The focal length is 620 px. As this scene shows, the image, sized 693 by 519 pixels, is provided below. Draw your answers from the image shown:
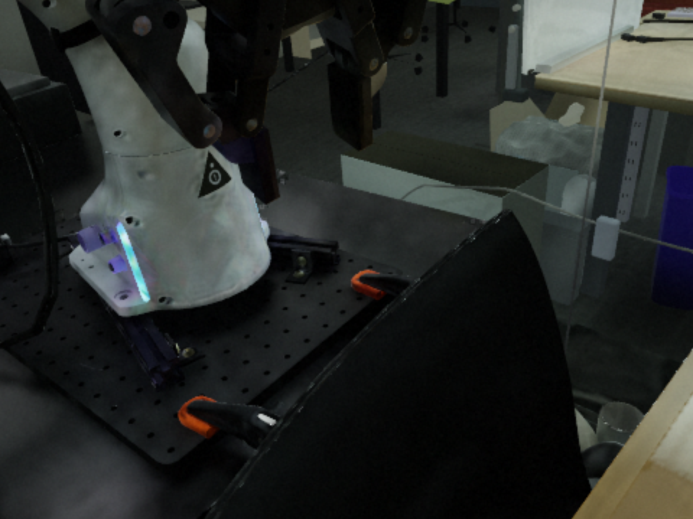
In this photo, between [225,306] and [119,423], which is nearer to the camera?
[119,423]

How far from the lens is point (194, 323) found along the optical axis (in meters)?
0.588

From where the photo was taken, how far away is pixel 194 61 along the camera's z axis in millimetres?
484

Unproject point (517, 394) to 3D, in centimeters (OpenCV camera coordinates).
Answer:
(15.4, 12.2, 56.8)

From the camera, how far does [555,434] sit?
24.11 inches

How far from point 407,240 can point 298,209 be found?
0.167 m

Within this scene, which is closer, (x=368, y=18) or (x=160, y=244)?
(x=368, y=18)

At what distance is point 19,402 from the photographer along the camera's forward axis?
53.1 centimetres

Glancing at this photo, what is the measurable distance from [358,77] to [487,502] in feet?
1.548

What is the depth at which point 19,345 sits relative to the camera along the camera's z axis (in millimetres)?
583

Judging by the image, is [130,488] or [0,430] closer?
[130,488]

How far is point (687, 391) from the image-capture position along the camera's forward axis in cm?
54.6

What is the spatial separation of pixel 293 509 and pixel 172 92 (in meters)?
0.250

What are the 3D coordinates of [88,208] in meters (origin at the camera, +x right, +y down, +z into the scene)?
(-0.248, -0.049, 0.591)

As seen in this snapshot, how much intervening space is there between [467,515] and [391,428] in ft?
0.671

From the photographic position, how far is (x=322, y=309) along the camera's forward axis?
58.9 cm

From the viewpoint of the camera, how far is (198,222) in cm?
53.2

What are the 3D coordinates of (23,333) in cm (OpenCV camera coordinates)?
(-29.4, 6.8, 55.4)

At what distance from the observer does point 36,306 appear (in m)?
0.640

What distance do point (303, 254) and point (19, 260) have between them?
14.23 inches

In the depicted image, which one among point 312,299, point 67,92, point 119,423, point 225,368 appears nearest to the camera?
point 119,423

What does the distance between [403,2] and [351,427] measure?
0.266m

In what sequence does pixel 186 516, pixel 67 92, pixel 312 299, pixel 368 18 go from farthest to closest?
1. pixel 67 92
2. pixel 312 299
3. pixel 186 516
4. pixel 368 18
